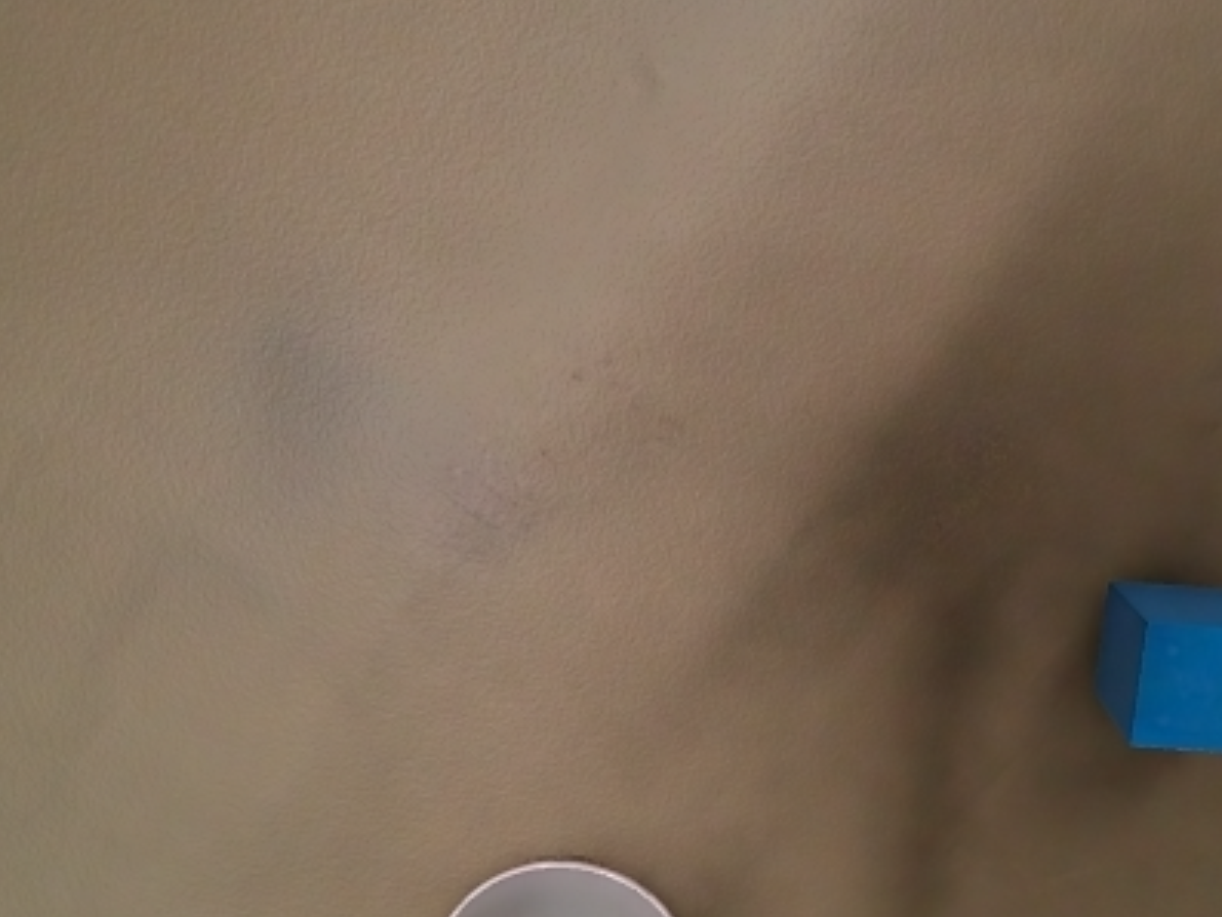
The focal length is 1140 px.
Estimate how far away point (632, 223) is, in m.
0.309
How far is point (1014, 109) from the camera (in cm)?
30.3
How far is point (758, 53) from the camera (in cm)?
30.0
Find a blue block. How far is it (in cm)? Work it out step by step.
Pixel: (1177, 678)
Edges: (1180, 750), (1191, 588)
Size in pixels = sqrt((1191 - 1180)**2 + (750 - 588)**2) = 162 px
True size ~ 4.5 cm
Distance = focal length * true size / size in pixels = 1140 * 4.5 / 162 = 31.7 cm
